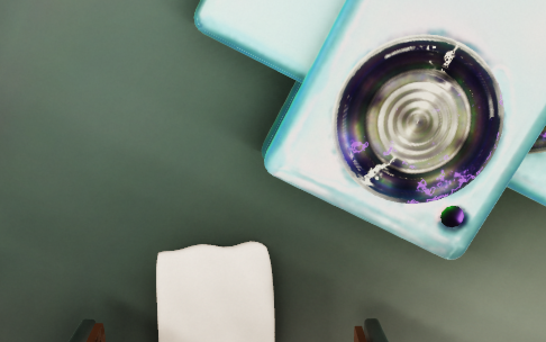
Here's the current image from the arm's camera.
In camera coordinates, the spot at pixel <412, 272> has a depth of nineteen centimetres.
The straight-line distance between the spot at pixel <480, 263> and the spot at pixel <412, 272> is two centimetres.
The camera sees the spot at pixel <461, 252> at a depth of sixteen centimetres.
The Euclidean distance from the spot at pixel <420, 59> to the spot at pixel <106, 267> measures eleven centimetres.
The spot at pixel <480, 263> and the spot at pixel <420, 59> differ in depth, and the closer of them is the spot at pixel <420, 59>.
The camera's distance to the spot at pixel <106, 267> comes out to nineteen centimetres.
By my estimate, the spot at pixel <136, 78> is seventeen centimetres from the camera.
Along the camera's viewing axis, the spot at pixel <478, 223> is sixteen centimetres out.
